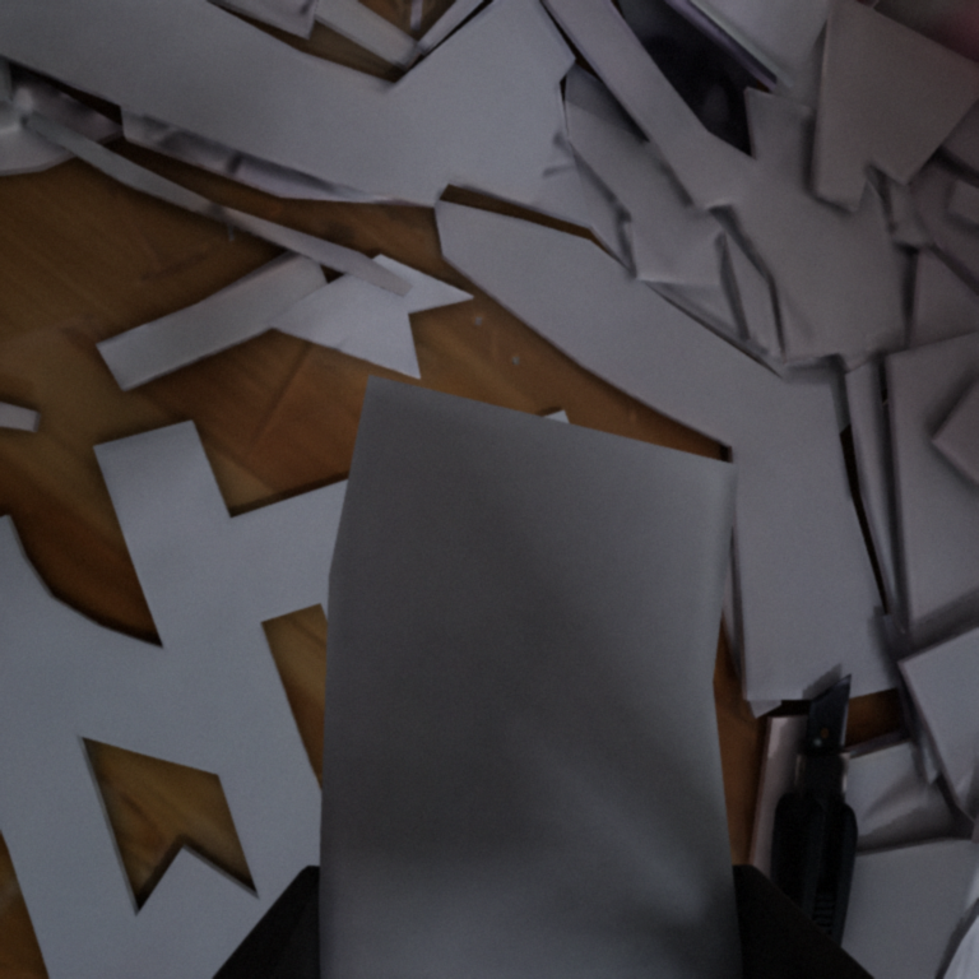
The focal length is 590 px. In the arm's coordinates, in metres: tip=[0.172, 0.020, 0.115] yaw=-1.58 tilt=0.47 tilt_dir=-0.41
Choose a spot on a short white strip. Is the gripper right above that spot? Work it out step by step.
Short white strip: pixel (194, 338)
Spot straight below the gripper: (430, 685)
Gap right in the picture ~ -0.095 m
Gap up in the picture ~ 0.136 m
Picture right, in the arm's axes = (cos(yaw), sin(yaw)) = (cos(-1.58), sin(-1.58)) = (-0.009, -1.000)
Picture up, in the arm's axes = (-sin(yaw), cos(yaw)) = (1.000, -0.009)
Move = gap right * picture right + gap up * picture up = -0.095 * (-0.009, -1.000) + 0.136 * (1.000, -0.009) = (0.137, 0.094) m
New position = tip + move = (0.172, 0.020) + (0.137, 0.094) = (0.309, 0.114) m
Length of the move = sqrt(0.137**2 + 0.094**2) = 0.166 m
Lined up (within 0.02 m)? 0.166 >= 0.02, so no
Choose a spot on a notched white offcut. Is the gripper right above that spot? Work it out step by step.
Notched white offcut: pixel (344, 307)
Spot straight below the gripper: (430, 685)
Gap right in the picture ~ -0.038 m
Gap up in the picture ~ 0.154 m
Picture right, in the arm's axes = (cos(yaw), sin(yaw)) = (cos(-1.58), sin(-1.58)) = (-0.009, -1.000)
Picture up, in the arm's axes = (-sin(yaw), cos(yaw)) = (1.000, -0.009)
Move = gap right * picture right + gap up * picture up = -0.038 * (-0.009, -1.000) + 0.154 * (1.000, -0.009) = (0.154, 0.037) m
New position = tip + move = (0.172, 0.020) + (0.154, 0.037) = (0.326, 0.057) m
Length of the move = sqrt(0.154**2 + 0.037**2) = 0.158 m
Lined up (within 0.02 m)? 0.158 >= 0.02, so no
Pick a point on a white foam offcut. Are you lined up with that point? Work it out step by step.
White foam offcut: pixel (762, 420)
Spot straight below the gripper: (430, 685)
Gap right in the picture ~ 0.153 m
Gap up in the picture ~ 0.115 m
Picture right, in the arm's axes = (cos(yaw), sin(yaw)) = (cos(-1.58), sin(-1.58)) = (-0.009, -1.000)
Picture up, in the arm's axes = (-sin(yaw), cos(yaw)) = (1.000, -0.009)
Move = gap right * picture right + gap up * picture up = 0.153 * (-0.009, -1.000) + 0.115 * (1.000, -0.009) = (0.114, -0.154) m
New position = tip + move = (0.172, 0.020) + (0.114, -0.154) = (0.286, -0.134) m
Length of the move = sqrt(0.114**2 + (-0.154)**2) = 0.192 m
Lined up (within 0.02 m)? 0.192 >= 0.02, so no
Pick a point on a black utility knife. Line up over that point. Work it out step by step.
Black utility knife: pixel (815, 825)
Spot straight below the gripper: (430, 685)
Gap right in the picture ~ 0.154 m
Gap up in the picture ~ -0.057 m
Picture right, in the arm's axes = (cos(yaw), sin(yaw)) = (cos(-1.58), sin(-1.58)) = (-0.009, -1.000)
Picture up, in the arm's axes = (-sin(yaw), cos(yaw)) = (1.000, -0.009)
Move = gap right * picture right + gap up * picture up = 0.154 * (-0.009, -1.000) + (-0.057) * (1.000, -0.009) = (-0.058, -0.153) m
New position = tip + move = (0.172, 0.020) + (-0.058, -0.153) = (0.114, -0.133) m
Length of the move = sqrt((-0.058)**2 + (-0.153)**2) = 0.164 m
Lined up to begin with (within 0.02 m)? 0.164 >= 0.02, so no
